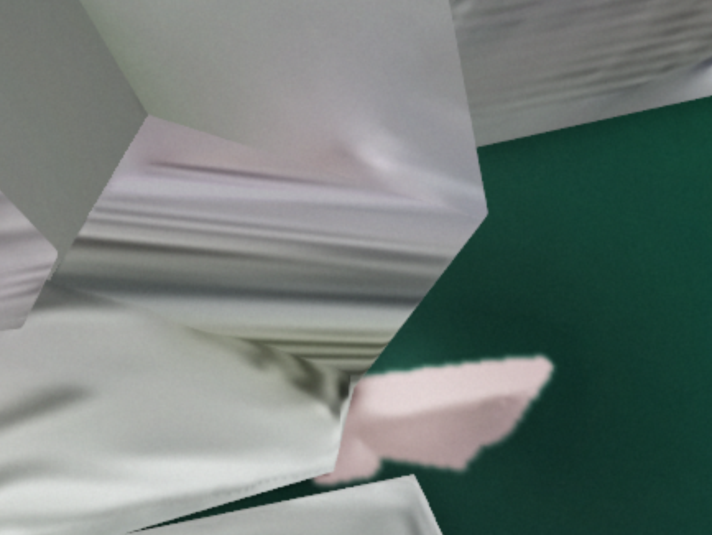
quick q: the white cloth at (x=188, y=417) under 60 cm from the cam?

Nope

How far is the spot at (x=615, y=61) to the white cloth at (x=188, y=417)?

21.1 cm

Estimate the camera's range to the spot at (x=275, y=120).

114.9 cm

Please tell me the depth of the spot at (x=163, y=491) as seen from the camera.

120.4 cm

Compute the depth of the spot at (x=446, y=252) in camera coordinates.

117.7 cm

From the camera, how far is the spot at (x=428, y=226)?

116.6 cm

How far is the spot at (x=148, y=478) from where the picture was taken?

120.2 cm

Checking: how far is the spot at (x=78, y=450) from my camera right now?

119.0 cm

